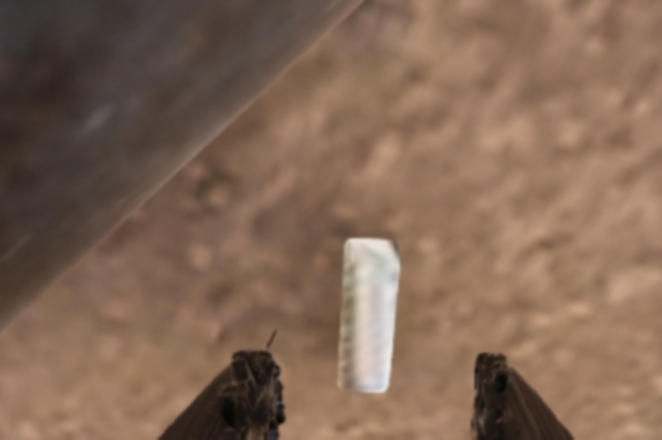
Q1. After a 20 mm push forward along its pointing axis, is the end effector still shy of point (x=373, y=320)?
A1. no

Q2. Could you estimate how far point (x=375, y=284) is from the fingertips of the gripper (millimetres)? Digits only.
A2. 14

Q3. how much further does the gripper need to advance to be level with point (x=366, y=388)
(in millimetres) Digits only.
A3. 10

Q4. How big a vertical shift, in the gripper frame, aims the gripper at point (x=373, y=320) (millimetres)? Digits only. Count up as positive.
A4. 3

